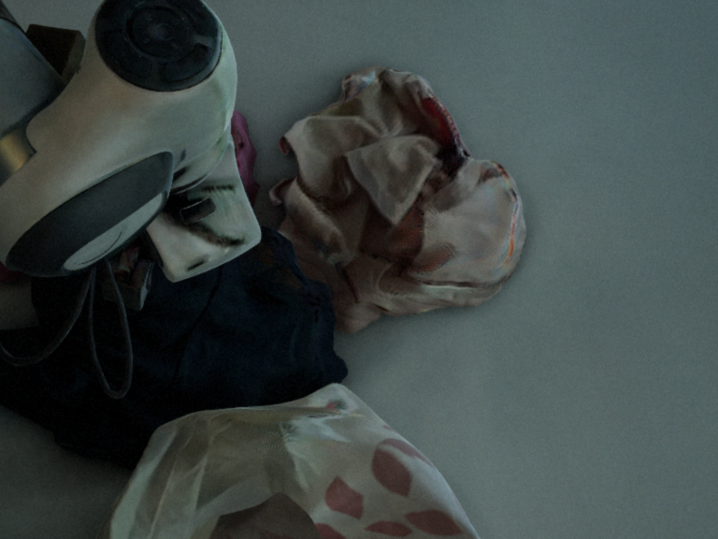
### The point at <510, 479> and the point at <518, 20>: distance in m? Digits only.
0.40

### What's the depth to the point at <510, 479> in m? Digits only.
1.63

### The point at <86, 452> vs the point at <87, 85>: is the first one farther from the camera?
Yes.

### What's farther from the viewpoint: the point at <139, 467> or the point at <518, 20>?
point at <518, 20>

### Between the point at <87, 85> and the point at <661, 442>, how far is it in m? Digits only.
0.71

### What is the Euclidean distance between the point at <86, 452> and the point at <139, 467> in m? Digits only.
0.13

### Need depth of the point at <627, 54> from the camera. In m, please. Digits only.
1.76

